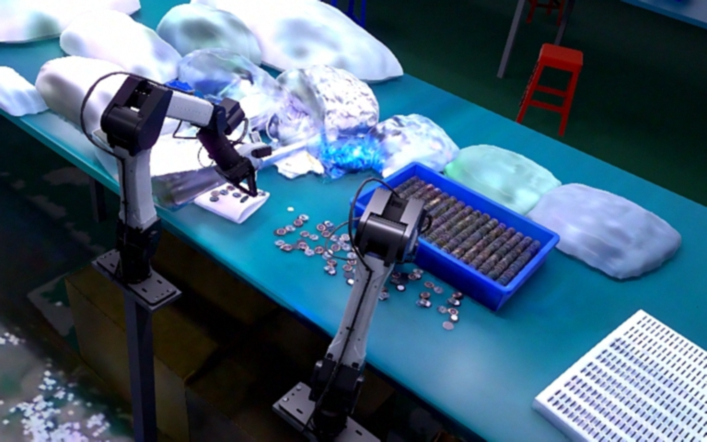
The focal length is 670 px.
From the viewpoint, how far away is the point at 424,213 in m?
1.489

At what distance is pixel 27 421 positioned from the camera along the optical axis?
209.2cm

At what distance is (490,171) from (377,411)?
0.763 meters

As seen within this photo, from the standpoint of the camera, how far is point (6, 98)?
1.971 metres

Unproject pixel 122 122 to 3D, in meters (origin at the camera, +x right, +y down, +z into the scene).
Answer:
(-0.429, -0.184, 1.245)

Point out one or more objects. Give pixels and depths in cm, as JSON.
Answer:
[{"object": "white sheet", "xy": [226, 206], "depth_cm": 174.1}, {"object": "pale lavender bag", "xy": [617, 227], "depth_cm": 179.9}]

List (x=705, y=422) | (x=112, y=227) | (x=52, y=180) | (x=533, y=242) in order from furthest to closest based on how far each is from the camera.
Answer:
(x=52, y=180)
(x=112, y=227)
(x=533, y=242)
(x=705, y=422)

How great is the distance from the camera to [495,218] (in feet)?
5.934

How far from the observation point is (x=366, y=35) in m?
2.449

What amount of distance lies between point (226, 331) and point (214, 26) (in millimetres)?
1074

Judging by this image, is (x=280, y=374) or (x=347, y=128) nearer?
(x=280, y=374)

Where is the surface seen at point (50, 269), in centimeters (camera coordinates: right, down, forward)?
(-118.7, 18.9, 261.9)

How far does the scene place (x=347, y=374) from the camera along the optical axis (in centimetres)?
116.3

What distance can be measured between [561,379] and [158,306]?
2.818ft

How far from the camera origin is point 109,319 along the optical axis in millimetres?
1981

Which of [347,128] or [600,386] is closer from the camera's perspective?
[600,386]

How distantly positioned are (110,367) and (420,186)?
1.154 metres

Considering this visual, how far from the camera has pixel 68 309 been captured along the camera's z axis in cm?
246.7
